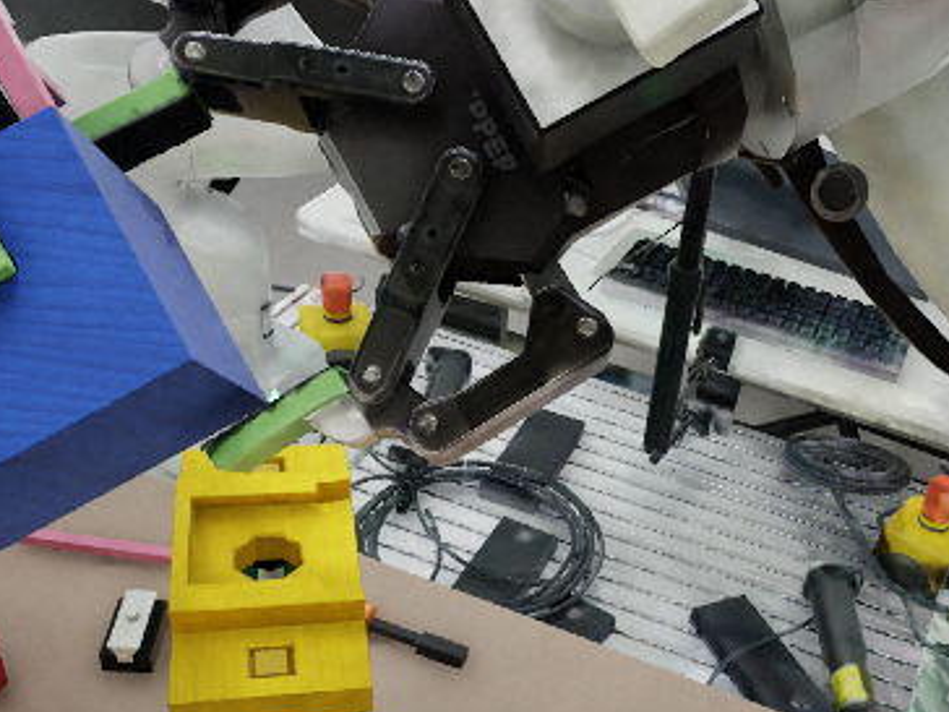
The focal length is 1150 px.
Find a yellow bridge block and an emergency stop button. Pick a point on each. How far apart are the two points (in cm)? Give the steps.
Yellow bridge block: at (207, 509), depth ≈ 46.1 cm
Emergency stop button: at (932, 525), depth ≈ 110.7 cm
Offset across the image ≈ 49.1 cm
Depth offset = 110.7 - 46.1 = 64.6 cm
Distance = sqrt(offset across the image^2 + depth offset^2) = sqrt(49.1^2 + 64.6^2) = 81.1 cm
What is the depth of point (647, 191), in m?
0.306
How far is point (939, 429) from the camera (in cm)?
123.3
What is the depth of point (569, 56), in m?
0.261
